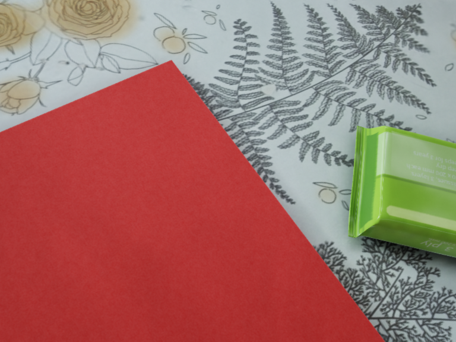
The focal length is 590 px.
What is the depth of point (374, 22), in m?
0.308
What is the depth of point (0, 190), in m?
0.222
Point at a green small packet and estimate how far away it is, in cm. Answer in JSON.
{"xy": [385, 202], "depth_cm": 23.4}
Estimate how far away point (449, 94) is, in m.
0.293
